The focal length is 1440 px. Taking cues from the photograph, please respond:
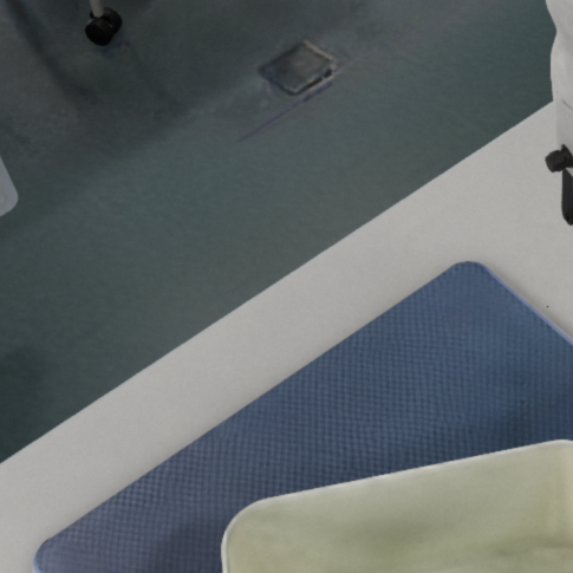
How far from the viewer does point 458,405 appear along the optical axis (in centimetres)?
107.9

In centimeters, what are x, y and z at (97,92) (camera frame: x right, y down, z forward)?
(-34.0, -35.0, 263.4)

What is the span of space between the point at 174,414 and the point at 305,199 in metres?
1.241

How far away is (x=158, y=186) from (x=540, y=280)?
135.1 cm

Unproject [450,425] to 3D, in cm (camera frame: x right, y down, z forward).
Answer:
(12.2, 10.4, 106.9)

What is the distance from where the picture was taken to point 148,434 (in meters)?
1.144

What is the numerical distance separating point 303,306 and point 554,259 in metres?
0.212

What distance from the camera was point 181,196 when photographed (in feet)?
7.936

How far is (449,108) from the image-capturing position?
8.016ft

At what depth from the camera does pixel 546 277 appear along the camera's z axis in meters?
1.173

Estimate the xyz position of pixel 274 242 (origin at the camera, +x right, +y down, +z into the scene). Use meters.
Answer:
(-0.018, -0.070, 2.311)

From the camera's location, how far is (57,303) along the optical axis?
231.1 centimetres

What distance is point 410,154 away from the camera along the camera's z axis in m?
2.387

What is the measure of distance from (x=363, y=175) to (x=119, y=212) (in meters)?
0.409

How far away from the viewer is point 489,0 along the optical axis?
2610mm

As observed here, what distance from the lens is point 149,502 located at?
1075 millimetres
